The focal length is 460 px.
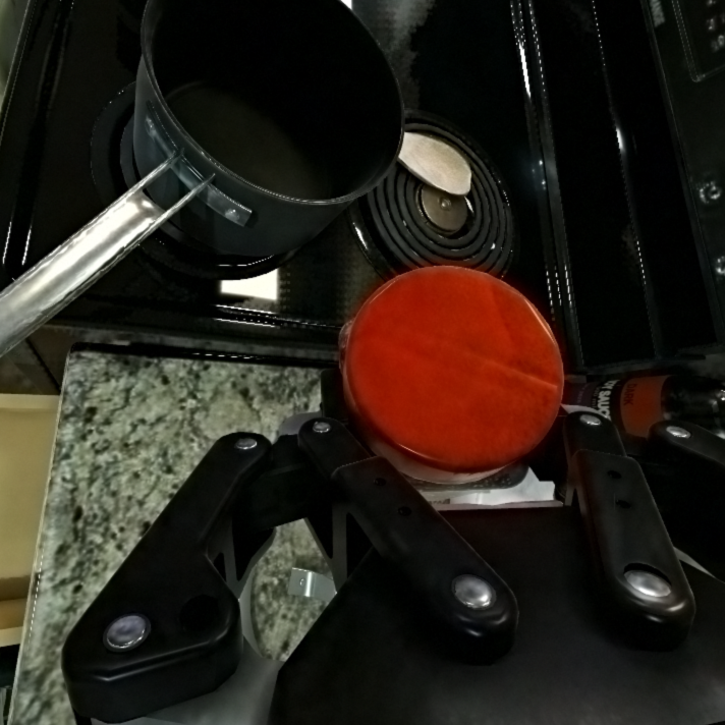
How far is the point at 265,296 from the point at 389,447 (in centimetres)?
28.5

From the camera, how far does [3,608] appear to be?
15.31 inches

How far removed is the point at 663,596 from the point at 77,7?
0.49 metres

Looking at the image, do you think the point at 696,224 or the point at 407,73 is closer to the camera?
the point at 696,224

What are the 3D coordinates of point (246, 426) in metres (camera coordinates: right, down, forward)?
(-0.103, 0.053, 0.408)

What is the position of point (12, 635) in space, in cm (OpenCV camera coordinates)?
(-25.6, 19.6, 34.9)

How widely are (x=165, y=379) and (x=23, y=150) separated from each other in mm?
193

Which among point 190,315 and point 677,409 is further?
point 677,409

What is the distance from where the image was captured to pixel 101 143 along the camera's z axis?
1.063 ft

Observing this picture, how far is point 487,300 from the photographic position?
0.12 meters

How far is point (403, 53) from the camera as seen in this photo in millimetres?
500

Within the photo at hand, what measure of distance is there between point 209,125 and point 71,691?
387 mm

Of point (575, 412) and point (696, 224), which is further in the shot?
point (696, 224)

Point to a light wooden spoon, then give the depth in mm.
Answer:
(432, 152), 472 mm

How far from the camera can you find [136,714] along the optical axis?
0.215 feet

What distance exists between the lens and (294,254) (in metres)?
0.39

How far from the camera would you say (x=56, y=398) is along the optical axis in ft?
1.24

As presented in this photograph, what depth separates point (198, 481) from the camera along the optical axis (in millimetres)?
97

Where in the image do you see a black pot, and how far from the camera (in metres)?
(268,158), 0.378 metres
